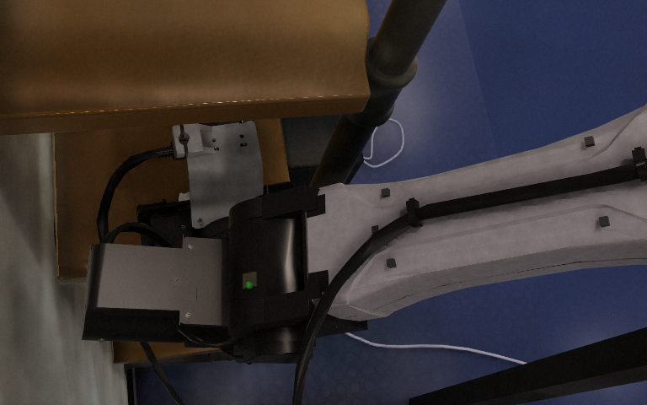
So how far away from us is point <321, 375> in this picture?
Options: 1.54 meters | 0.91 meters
1.54 meters

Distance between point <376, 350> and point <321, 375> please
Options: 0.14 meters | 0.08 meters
0.14 meters

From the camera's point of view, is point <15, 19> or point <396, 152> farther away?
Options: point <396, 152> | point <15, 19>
point <396, 152>

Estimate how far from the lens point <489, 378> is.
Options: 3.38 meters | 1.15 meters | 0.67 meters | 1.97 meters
1.15 meters

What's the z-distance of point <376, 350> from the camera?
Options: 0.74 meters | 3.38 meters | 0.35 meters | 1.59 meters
1.59 meters

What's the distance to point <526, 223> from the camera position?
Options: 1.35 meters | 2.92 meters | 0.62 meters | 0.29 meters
0.29 meters

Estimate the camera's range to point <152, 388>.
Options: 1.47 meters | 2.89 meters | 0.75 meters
1.47 meters

